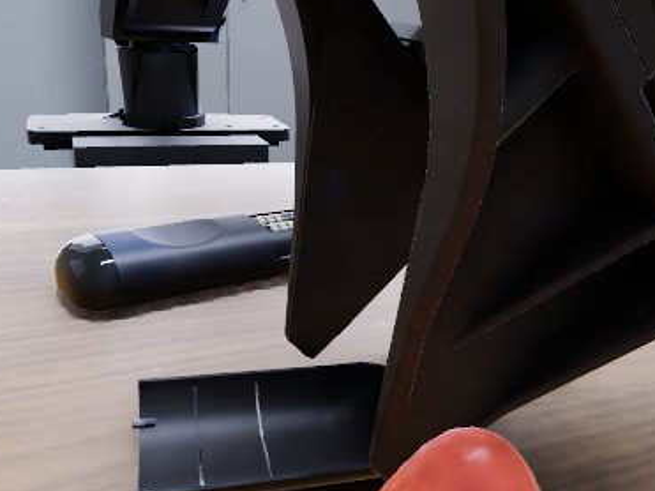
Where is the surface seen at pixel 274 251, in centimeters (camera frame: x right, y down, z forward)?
(-2.0, 0.2, 26.8)

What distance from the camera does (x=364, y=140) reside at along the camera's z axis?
0.185 m

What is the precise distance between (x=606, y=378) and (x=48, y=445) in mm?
161

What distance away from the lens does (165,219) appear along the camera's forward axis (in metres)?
0.342

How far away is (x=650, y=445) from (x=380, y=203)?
98mm

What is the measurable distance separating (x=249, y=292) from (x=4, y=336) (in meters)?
0.084

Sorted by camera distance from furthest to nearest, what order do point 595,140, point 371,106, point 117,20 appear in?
point 117,20 → point 371,106 → point 595,140

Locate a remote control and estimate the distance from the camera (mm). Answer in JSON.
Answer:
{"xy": [158, 274], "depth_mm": 243}

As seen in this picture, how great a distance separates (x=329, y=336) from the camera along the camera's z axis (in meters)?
0.200

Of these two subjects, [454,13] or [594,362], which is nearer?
[454,13]

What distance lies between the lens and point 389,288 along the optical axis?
27.3 cm

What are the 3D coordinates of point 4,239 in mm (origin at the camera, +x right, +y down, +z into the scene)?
(-139, -3, 306)

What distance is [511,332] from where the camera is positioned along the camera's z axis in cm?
13.9

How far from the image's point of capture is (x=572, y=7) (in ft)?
0.319

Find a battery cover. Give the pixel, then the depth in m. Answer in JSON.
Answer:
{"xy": [293, 433], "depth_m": 0.175}

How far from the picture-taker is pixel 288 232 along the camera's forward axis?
0.910 ft

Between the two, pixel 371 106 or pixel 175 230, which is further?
pixel 175 230

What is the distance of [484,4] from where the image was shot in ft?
0.307

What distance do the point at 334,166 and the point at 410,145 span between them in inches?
0.92
